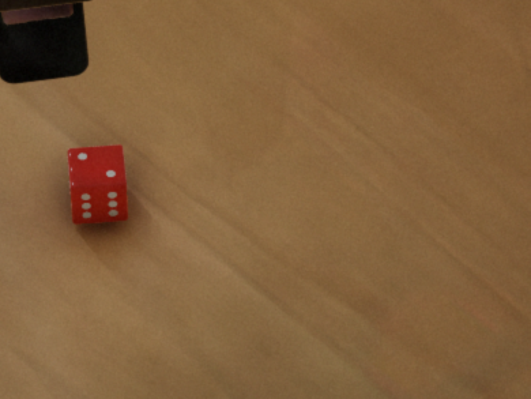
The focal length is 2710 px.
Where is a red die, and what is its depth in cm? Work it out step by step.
Location: (89, 184)
Endpoints: (95, 146), (100, 221)
Apparent size = sqrt((100 - 95)^2 + (221 - 146)^2) = 75 px
Actual size: about 2.1 cm
Depth = focal length * actual size / apparent size = 2710 * 2.1 / 75 = 75.9 cm
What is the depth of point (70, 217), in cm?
74.3
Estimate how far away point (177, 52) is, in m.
0.785
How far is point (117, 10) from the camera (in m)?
0.798
